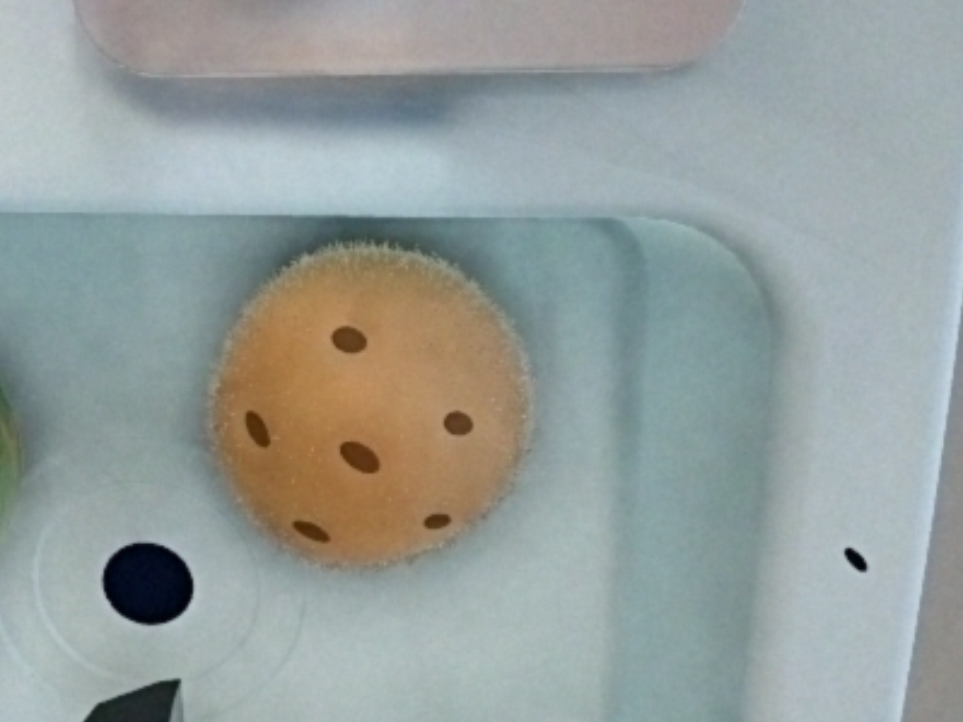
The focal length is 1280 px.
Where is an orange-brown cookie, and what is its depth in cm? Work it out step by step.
Location: (416, 389)
Edges: (231, 500), (500, 311)
Size in the image = sqrt((500 - 231)**2 + (500 - 311)**2) = 329 px
Real size ~ 5.7 cm
Depth = focal length * real size / size in the image = 1280 * 5.7 / 329 = 22.2 cm
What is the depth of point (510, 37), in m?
0.16
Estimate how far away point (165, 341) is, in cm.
23.7
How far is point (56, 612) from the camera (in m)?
0.26
